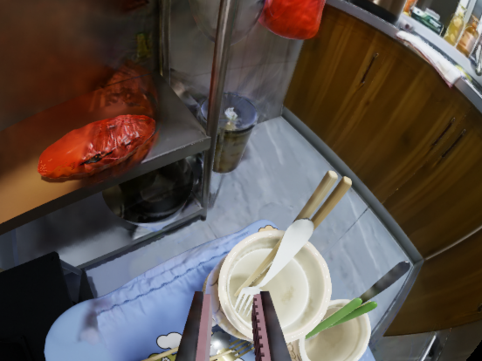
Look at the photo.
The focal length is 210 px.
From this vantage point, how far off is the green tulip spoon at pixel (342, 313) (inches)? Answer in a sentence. I'd estimate 5.5 inches.
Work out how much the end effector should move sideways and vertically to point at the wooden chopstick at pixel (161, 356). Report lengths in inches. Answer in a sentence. Shift 3.4 inches left and 7.7 inches down.
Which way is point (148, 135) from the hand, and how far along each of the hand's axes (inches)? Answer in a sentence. It's 6.8 inches left, 1.8 inches up and 14.6 inches forward.
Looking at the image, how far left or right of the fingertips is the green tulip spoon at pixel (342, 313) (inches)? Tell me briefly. Looks like 4.0 inches right.
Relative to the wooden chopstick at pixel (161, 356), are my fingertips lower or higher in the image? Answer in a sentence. In the image, the fingertips appear higher than the wooden chopstick at pixel (161, 356).
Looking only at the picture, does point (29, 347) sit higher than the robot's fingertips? No.
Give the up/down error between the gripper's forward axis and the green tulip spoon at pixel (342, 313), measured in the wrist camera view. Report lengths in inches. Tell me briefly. Estimate: 3.1 inches down.
